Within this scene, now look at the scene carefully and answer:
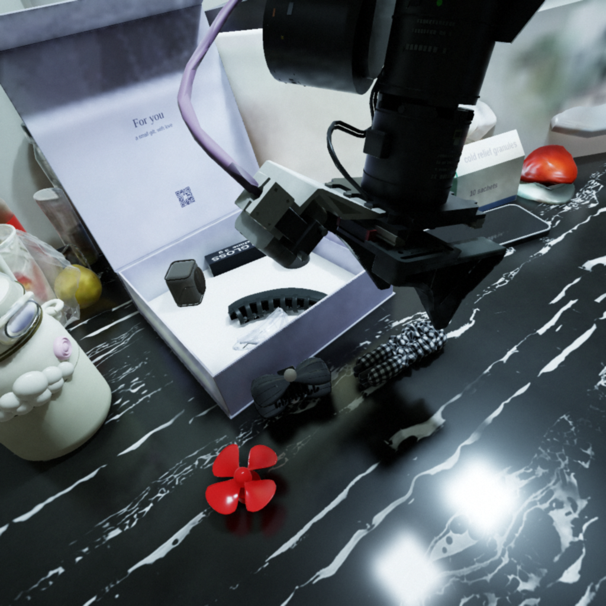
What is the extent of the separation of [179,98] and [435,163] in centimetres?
14.7

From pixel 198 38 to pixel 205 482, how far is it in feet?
1.546

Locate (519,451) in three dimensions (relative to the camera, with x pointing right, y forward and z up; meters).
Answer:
(0.165, 0.302, -0.113)

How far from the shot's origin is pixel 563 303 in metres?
0.407

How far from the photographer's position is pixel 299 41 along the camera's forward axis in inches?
8.94

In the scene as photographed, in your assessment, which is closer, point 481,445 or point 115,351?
point 481,445

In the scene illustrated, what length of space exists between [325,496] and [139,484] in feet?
0.506

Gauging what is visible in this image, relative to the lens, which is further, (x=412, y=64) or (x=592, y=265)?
(x=592, y=265)

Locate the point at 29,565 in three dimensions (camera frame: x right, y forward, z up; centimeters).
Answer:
(-20.2, 29.2, -19.3)

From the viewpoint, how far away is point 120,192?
0.447m

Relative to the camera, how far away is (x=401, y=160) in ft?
0.751

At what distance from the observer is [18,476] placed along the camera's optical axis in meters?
0.349

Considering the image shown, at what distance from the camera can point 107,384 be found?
39.1 centimetres

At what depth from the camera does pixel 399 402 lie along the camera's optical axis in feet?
1.144

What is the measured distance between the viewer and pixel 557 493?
0.277 meters

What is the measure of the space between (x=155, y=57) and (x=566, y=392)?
52.6 cm

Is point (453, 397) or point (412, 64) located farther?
point (453, 397)
